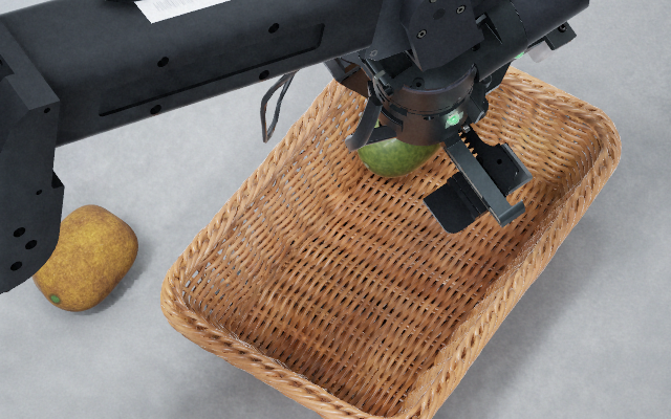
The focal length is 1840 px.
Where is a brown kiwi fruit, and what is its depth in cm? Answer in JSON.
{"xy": [78, 286], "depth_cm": 121.2}
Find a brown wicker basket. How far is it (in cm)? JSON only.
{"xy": [221, 227], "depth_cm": 119.9}
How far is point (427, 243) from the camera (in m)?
1.255
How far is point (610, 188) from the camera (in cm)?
129.1
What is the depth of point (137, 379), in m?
1.210
